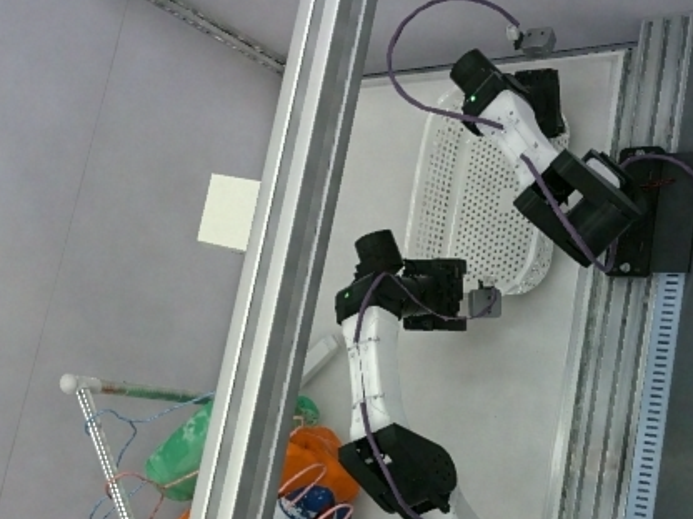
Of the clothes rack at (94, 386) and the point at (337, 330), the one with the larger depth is the point at (337, 330).
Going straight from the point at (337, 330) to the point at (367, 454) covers 0.6 m.
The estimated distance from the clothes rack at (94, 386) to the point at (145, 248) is 0.4 m.
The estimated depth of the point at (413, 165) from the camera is 2.1 m.
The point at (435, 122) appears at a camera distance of 1.9 m.
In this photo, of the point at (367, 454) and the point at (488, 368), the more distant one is the point at (488, 368).
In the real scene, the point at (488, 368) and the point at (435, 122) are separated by 0.4 m, point to point.
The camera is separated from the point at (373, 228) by 2.1 m.
